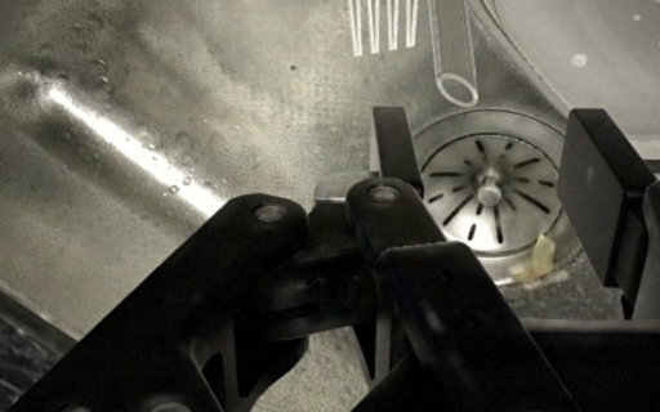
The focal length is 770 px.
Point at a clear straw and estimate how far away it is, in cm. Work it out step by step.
Pixel: (451, 71)
Opposite edges: (433, 55), (472, 51)
Size in pixels = sqrt((472 - 433)**2 + (55 - 51)**2) = 39 px
Real size ~ 1.0 cm
Distance = focal length * real size / size in pixels = 770 * 1.0 / 39 = 19.7 cm
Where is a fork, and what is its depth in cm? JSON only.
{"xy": [355, 14], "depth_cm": 23.8}
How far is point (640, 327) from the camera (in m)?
0.099
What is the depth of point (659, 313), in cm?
10.8
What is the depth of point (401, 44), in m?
0.393
